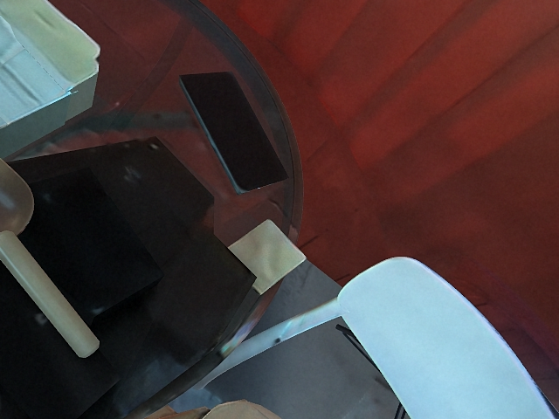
Input: The black phone located at column 261, row 161 vs the bronze-brown scoop located at column 42, row 291: is the first one nearer the camera? Write 1 for yes and 0 for no.
Output: 0
Input: Taking 60 cm as the threshold, is point column 173, row 272 beyond it from the camera? Write 1 for yes and 0 for no.
Output: 0
Input: Which is farther away in this picture, point column 229, row 72 or point column 268, row 282? Answer in a sentence.
Output: It would be point column 229, row 72.
Input: Next, the distance between the black phone located at column 261, row 161 and the bronze-brown scoop located at column 42, row 291. Tell me briefly.
Output: Around 27.5 cm.
Input: For this image, is the camera closer to point column 167, row 167 or not, when compared with point column 73, row 294? Write 1 for yes and 0 for no.
Output: 0
Input: Give me the range from the camera to point column 444, row 406. Answer in a sentence.
Output: Point column 444, row 406 sits about 47.6 cm away.
